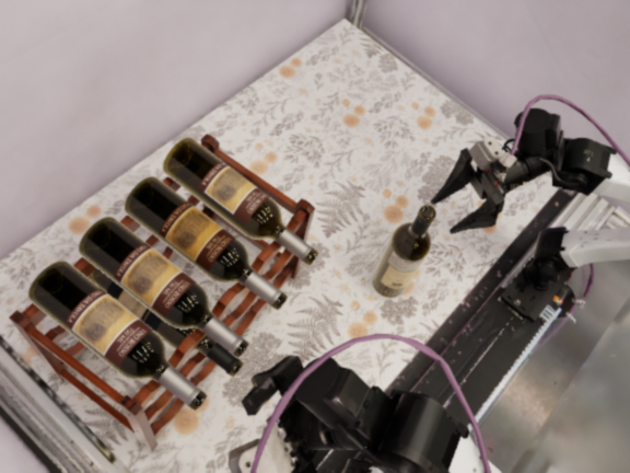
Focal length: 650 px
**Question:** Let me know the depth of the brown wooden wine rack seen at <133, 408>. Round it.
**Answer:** Approximately 0.9m.

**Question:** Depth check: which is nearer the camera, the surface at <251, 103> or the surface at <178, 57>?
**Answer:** Closer: the surface at <178, 57>

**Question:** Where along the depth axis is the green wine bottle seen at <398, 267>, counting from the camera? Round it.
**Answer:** I'd estimate 1.2m.

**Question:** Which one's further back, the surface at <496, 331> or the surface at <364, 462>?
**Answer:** The surface at <496, 331> is the farther one.

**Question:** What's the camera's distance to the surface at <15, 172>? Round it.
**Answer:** It's about 1.1m away.

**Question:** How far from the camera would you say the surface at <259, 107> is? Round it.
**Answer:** It's 1.5m away.

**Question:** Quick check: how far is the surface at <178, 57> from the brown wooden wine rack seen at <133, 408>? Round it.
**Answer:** That's roughly 0.7m.

